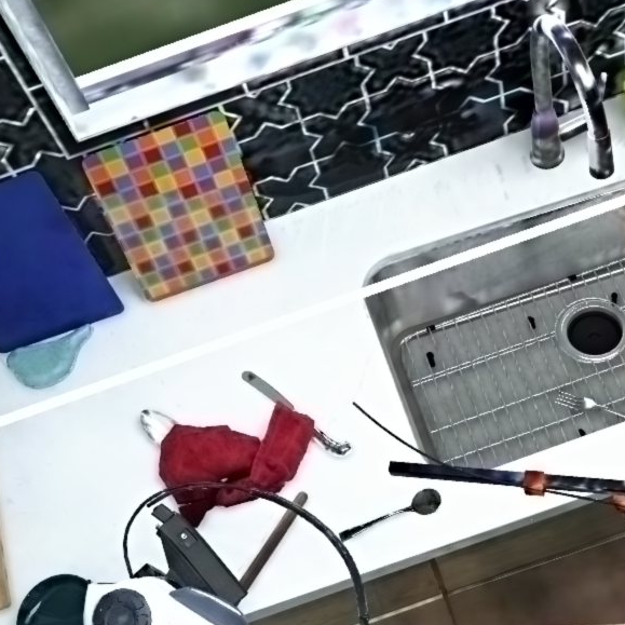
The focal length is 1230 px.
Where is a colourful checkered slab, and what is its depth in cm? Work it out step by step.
Pixel: (211, 230)
Edges: (114, 232), (249, 182)
Span in pixels = √((249 - 114)² + (232 - 182)²) = 144 px
Real span ≈ 22.7 cm
Depth = focal length · real span / span in pixels = 1230 · 22.7 / 144 = 193.9 cm
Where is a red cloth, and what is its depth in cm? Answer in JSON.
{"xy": [260, 472], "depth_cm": 183.0}
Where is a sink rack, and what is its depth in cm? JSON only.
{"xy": [582, 433], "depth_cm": 204.0}
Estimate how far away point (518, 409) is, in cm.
211.7
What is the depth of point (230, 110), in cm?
185.3
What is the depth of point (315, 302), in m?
2.00
